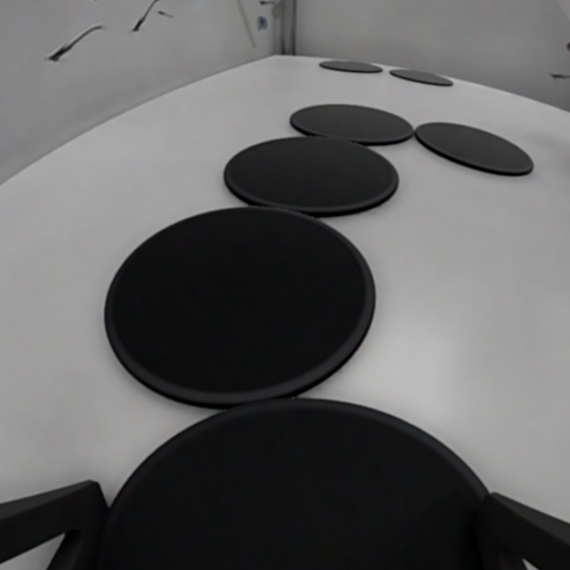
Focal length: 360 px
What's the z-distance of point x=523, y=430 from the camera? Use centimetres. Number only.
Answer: 10
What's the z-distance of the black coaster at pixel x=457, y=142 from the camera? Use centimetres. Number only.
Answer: 27
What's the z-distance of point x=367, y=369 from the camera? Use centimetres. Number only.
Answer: 12
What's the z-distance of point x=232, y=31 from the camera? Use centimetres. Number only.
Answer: 51
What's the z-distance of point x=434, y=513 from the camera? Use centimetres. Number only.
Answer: 8
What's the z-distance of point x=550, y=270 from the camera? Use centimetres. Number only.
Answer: 15
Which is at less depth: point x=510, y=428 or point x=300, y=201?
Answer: point x=510, y=428
